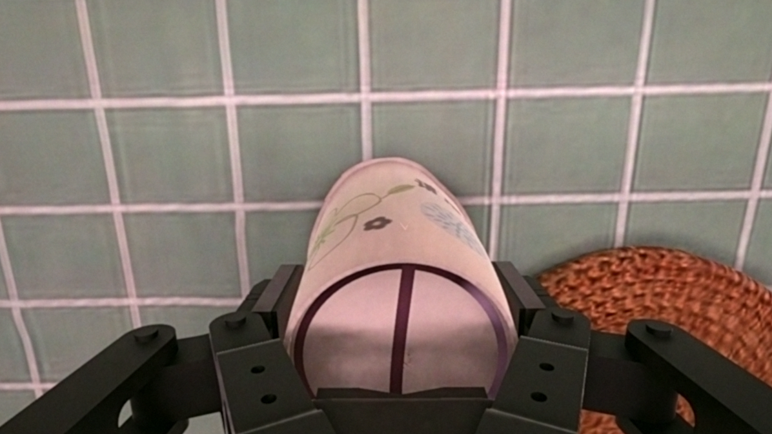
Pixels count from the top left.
- Is the spot at (681, 191) to the gripper's left or to its right?
A. right
B. left
- A.
- How far does the hand need to go straight ahead to be even with the spot at (681, 191)?
A. 30 mm
B. 59 mm
- A.
- Which way and how far, horizontally and vertically, to line the fingers up with the spot at (631, 116)?
A. right by 84 mm; up by 55 mm
B. left by 84 mm; down by 55 mm
C. left by 84 mm; up by 55 mm
D. right by 84 mm; down by 55 mm
- A.
